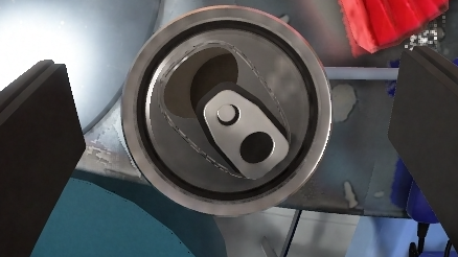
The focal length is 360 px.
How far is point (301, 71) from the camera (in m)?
0.090
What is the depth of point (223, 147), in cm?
8.5
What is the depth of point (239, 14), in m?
0.084
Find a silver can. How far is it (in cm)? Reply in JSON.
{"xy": [213, 115], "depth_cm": 8.6}
